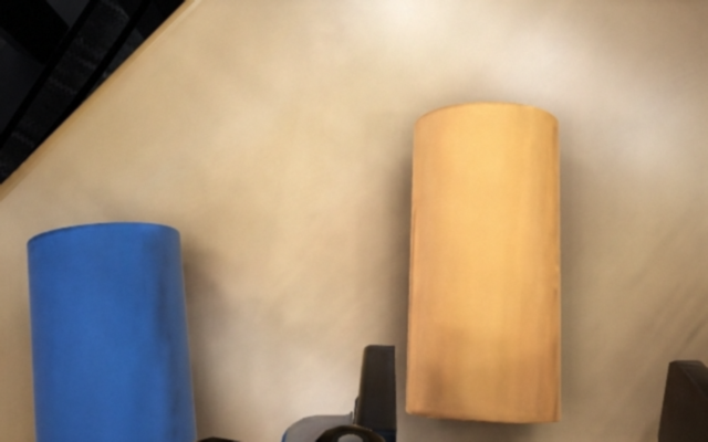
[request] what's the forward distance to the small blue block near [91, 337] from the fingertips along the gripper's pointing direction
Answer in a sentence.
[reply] The gripper's remaining advance to be level with the small blue block near [91, 337] is 6 mm.
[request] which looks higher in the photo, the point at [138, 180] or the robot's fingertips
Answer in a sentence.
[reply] In the photo, the point at [138, 180] appears higher than the robot's fingertips.
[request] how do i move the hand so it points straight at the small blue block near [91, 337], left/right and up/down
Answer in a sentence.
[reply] The lateral and vertical move bringing the gripper in line with the small blue block near [91, 337] is 98 mm left and 6 mm up.
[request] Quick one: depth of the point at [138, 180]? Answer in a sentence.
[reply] In this image, the depth of the point at [138, 180] is roughly 219 mm.
